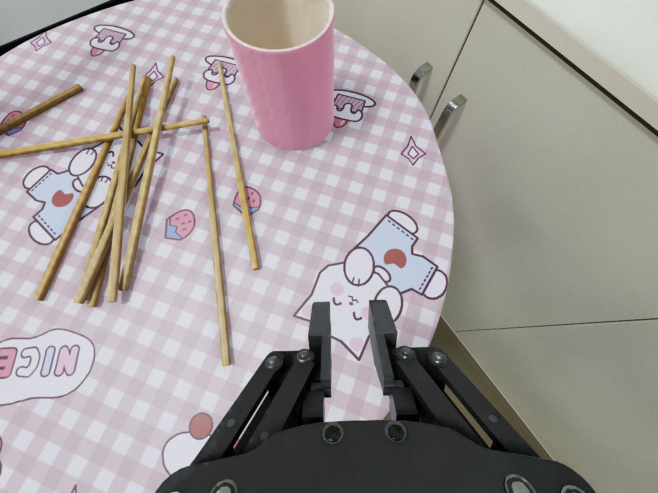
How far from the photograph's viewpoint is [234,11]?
227 millimetres

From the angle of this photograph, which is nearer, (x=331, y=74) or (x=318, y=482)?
(x=318, y=482)

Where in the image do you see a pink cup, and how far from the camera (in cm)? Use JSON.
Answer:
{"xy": [284, 63], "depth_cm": 20.9}

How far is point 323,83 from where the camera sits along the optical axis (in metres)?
0.243

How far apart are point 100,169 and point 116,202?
0.062 metres

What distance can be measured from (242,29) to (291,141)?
0.097 metres

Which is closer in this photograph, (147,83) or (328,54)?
(328,54)

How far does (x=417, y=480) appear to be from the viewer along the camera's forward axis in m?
0.060

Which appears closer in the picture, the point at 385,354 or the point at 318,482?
the point at 318,482

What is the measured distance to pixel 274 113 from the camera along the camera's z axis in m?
0.256

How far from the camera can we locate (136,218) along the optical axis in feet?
0.879

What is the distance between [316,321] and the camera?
0.361 feet

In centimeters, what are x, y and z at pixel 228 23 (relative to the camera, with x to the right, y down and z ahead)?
(-7.7, -17.2, 22.1)

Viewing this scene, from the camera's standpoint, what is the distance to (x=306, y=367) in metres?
0.091

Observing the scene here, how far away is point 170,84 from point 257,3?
14.9 centimetres

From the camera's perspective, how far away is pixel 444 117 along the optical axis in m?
0.423

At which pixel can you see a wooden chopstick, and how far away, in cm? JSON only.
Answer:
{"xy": [238, 170], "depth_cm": 29.1}

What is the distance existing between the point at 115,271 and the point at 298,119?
21.0cm

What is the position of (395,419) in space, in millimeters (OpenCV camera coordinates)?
(19, 50, 83)
